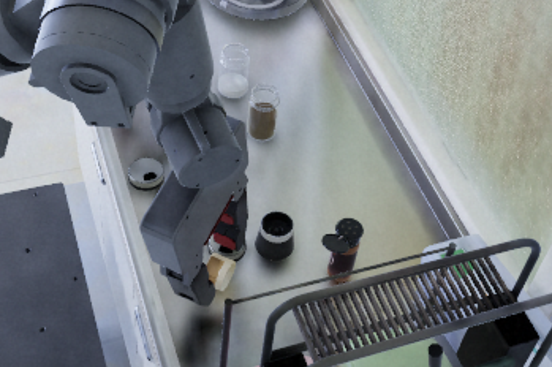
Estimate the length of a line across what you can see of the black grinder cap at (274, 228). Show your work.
Actual size ≈ 7.6 cm
Edge pixels: (274, 210), (274, 261)
Size in pixels = 261 - 210 = 51 px
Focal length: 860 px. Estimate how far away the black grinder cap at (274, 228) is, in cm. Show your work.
Depth = focal length · actual size / size in pixels = 860 · 7.6 / 51 = 128.2 cm
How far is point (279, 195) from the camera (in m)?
1.407
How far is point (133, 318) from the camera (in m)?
1.651
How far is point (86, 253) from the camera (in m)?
2.232
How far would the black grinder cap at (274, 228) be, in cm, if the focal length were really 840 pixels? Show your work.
Depth = focal length · actual size / size in pixels = 840 · 7.6 / 51 = 125.2 cm
